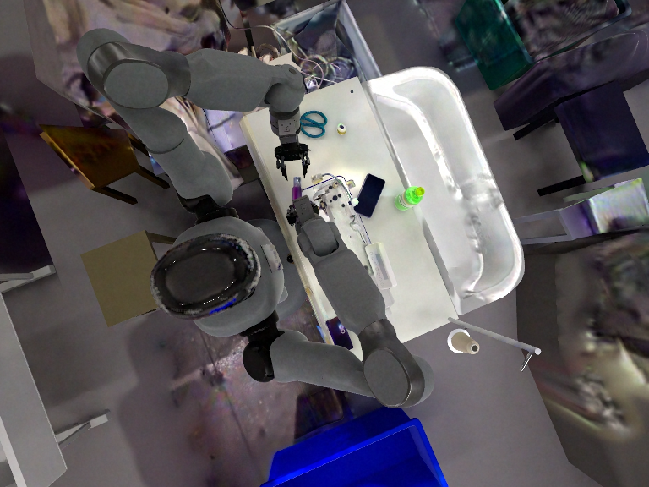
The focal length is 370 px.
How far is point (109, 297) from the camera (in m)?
1.645
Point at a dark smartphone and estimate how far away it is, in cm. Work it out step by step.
Location: (367, 210)
Edges: (360, 215), (376, 176)
Span in the image = sqrt((376 - 360)**2 + (215 - 176)**2) = 42 px
Physical span ~ 16.8 cm
Depth = focal length * physical span / span in the image = 370 * 16.8 / 42 = 148.0 cm
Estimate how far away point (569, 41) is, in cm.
190.2
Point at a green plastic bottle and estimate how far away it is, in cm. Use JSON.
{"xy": [403, 201], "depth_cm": 133.9}
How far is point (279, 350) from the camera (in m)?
0.819
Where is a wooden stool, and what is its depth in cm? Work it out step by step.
Location: (137, 257)
Edges: (124, 237), (152, 311)
Span in the image = sqrt((152 - 124)**2 + (311 - 237)**2) = 79 px
Physical span ~ 35.7 cm
Depth = focal length * physical span / span in the image = 370 * 35.7 / 79 = 167.2 cm
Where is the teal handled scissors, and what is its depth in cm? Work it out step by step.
Location: (322, 128)
Edges: (313, 110), (313, 137)
Span in the image = 137 - 110 = 27 px
Physical span ~ 10.9 cm
Depth = focal length * physical span / span in the image = 370 * 10.9 / 27 = 149.4 cm
